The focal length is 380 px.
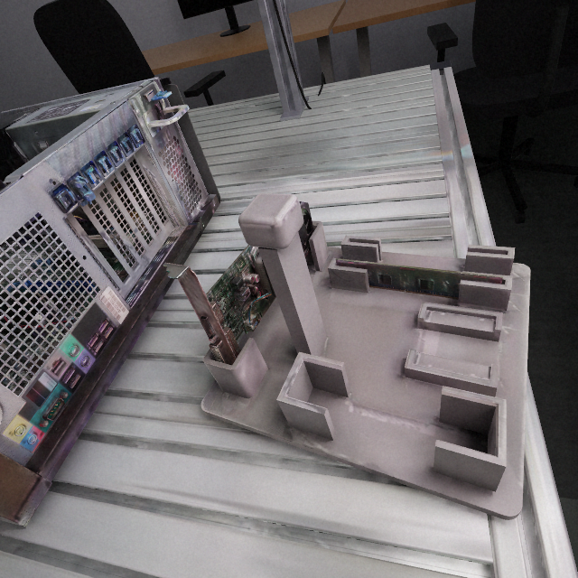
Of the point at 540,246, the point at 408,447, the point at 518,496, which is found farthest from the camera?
the point at 540,246

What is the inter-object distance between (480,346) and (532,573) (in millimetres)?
134

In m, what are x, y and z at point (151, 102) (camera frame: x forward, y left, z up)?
(0.419, 0.153, 0.207)

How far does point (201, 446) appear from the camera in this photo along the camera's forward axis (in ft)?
0.934

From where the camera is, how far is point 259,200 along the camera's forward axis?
222 millimetres

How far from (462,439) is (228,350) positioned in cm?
16.4

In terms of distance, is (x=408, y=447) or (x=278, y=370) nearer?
(x=408, y=447)

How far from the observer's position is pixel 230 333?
0.902ft

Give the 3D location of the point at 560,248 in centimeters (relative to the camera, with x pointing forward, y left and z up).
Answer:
(143.7, -103.4, 15.3)

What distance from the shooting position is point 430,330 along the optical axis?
29.8 cm

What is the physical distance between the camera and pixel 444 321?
290 millimetres

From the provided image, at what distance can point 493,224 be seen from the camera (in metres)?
1.623

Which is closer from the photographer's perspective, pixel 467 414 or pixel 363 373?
pixel 467 414

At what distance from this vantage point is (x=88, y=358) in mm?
335

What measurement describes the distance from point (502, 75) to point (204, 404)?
5.006 ft

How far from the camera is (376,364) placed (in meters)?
0.287

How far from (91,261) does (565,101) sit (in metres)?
1.648
